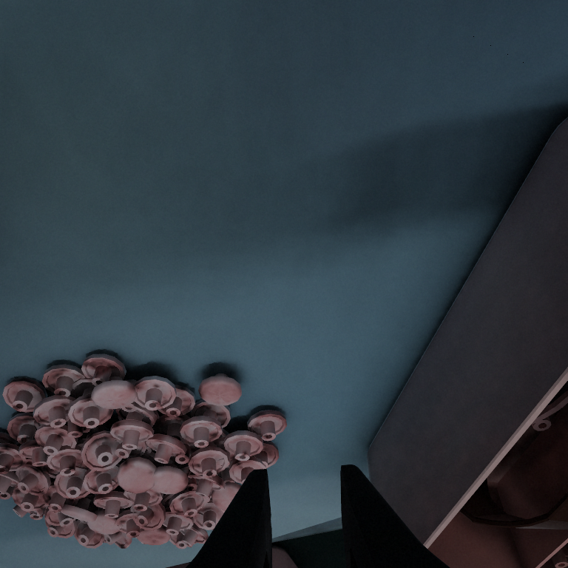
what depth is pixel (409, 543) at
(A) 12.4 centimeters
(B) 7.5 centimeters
(B) 7.5 centimeters
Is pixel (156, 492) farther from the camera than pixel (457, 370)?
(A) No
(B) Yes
(B) Yes
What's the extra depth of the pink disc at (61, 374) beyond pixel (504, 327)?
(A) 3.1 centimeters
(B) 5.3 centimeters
(B) 5.3 centimeters
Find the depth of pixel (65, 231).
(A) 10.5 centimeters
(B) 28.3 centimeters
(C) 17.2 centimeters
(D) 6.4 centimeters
(C) 17.2 centimeters
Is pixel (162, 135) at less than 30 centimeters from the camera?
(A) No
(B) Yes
(B) Yes
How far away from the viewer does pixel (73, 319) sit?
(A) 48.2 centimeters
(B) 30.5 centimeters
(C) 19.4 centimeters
(C) 19.4 centimeters
